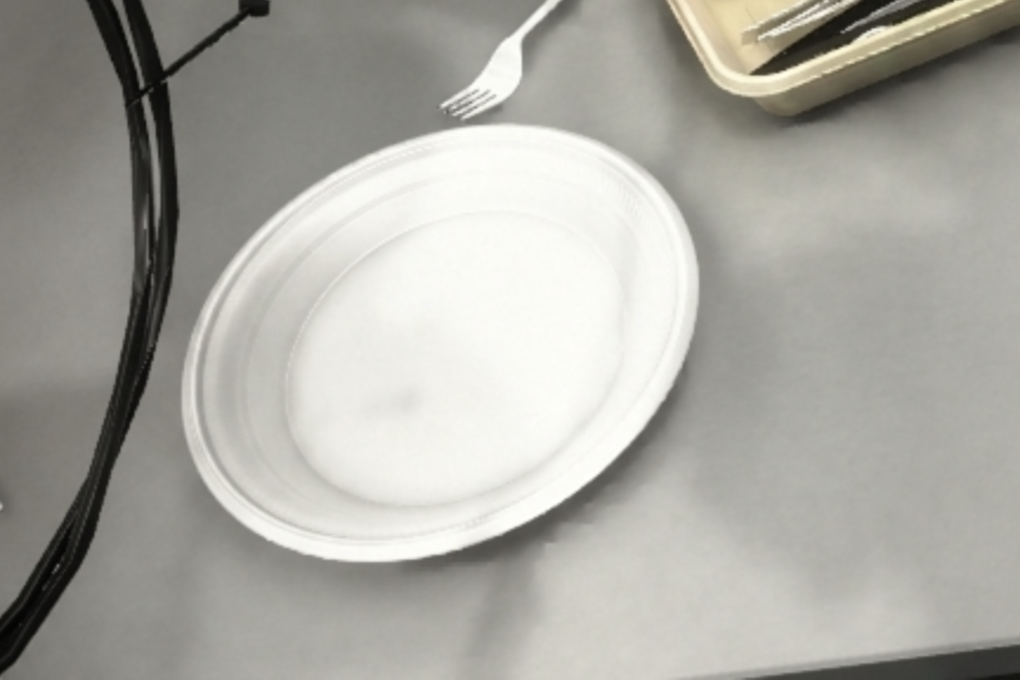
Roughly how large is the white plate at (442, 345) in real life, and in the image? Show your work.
True span ≈ 22.2 cm
Edges: (195, 464), (684, 220)
Apparent span = √((684 − 195)² + (464 − 220)²) = 546 px
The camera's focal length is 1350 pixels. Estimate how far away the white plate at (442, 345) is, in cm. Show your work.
Depth = focal length × true span ÷ apparent span = 1350 × 22.2 ÷ 546 = 54.9 cm
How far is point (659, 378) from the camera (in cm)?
52.2
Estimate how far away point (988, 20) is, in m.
0.61
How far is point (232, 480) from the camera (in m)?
0.54
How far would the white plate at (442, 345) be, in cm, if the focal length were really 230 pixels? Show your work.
Depth = focal length × true span ÷ apparent span = 230 × 22.2 ÷ 546 = 9.4 cm
